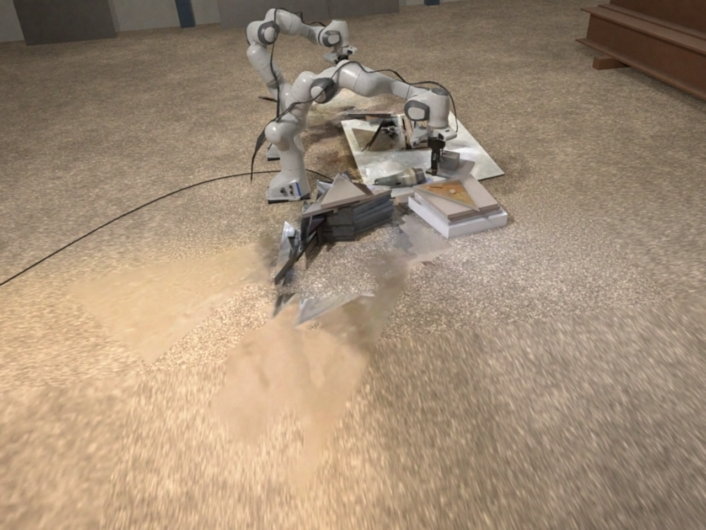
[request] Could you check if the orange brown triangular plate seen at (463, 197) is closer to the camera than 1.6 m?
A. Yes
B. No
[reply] B
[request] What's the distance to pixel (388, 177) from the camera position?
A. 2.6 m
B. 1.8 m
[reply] A
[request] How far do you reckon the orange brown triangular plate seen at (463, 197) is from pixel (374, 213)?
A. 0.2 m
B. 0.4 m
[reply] B
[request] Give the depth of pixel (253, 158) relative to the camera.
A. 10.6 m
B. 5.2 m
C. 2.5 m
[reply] C
